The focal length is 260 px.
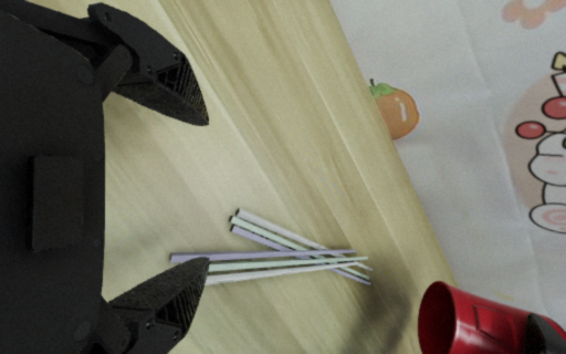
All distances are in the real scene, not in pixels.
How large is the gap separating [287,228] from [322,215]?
2.29 inches

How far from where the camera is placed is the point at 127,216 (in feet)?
0.752

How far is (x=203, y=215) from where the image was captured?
0.265m

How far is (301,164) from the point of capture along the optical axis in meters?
0.337

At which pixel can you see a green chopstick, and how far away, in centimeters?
(255, 263), 28.2 centimeters

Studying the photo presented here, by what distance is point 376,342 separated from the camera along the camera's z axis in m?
0.388

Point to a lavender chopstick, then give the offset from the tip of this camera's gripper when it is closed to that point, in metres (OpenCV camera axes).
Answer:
(180, 258), offset (-0.043, 0.066, 0.039)

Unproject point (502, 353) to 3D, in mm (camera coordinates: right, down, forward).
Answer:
(221, 177, 257)

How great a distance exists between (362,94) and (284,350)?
1.241ft

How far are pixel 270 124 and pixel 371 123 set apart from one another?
0.640 ft

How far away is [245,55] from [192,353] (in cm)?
32.5

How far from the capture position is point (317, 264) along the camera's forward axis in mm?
332

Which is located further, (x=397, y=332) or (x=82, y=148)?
(x=397, y=332)

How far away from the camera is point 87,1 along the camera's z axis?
225mm

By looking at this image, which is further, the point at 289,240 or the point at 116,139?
the point at 289,240

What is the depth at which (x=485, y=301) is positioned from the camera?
29.1cm

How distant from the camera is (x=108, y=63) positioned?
0.301 feet

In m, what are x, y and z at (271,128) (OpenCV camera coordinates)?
(-0.014, -0.060, 0.317)

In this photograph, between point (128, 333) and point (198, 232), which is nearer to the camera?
point (128, 333)
